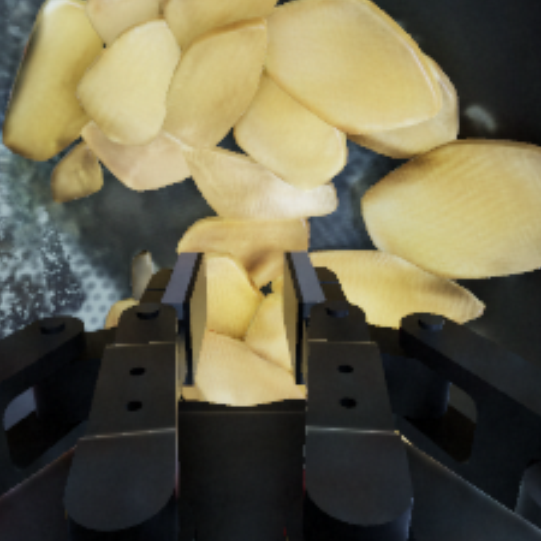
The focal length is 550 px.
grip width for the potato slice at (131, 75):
3 cm.
